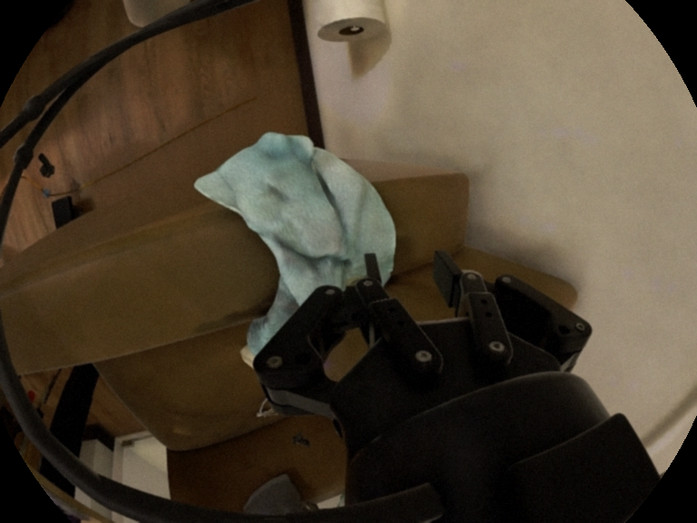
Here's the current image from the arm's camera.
(1) closer to camera: point (165, 86) or point (472, 114)?
a: point (472, 114) b: point (165, 86)
Solution: a: point (472, 114)
(2) At what distance from the camera does point (548, 174) appear?
a: 233 millimeters b: 146 millimeters c: 372 millimeters
Solution: a: 233 millimeters
(3) how far away is point (417, 172) from the camera in this shot
a: 1034 millimeters b: 542 millimeters c: 149 millimeters d: 284 millimeters
Solution: d: 284 millimeters
(4) between point (156, 426) and point (436, 321) which is further from camera
a: point (156, 426) b: point (436, 321)
Solution: a: point (156, 426)
(5) How far off is point (472, 114) from point (165, 86)?
a: 1498 millimeters b: 858 millimeters
Solution: b: 858 millimeters
